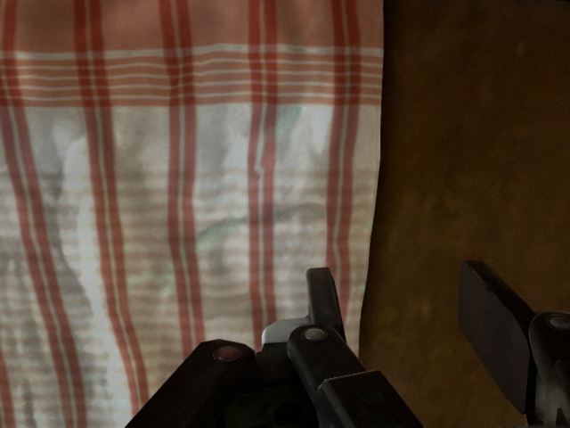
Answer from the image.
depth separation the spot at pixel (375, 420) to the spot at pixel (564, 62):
11.5 cm
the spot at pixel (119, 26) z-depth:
18.7 cm
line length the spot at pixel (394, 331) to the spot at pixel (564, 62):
11.9 cm
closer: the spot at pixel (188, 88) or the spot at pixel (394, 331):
the spot at pixel (188, 88)
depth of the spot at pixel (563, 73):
20.2 cm
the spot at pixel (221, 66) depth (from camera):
19.1 cm
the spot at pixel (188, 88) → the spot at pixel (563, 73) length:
13.3 cm
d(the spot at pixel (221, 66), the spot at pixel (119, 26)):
3.5 cm
